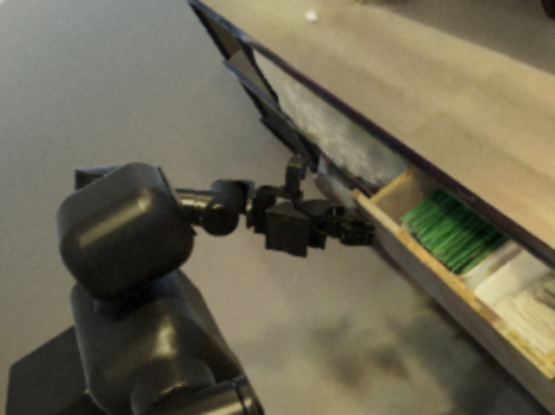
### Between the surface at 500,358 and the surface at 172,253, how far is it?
64 centimetres

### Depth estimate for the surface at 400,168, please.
191 centimetres

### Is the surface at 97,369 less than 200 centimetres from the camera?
yes

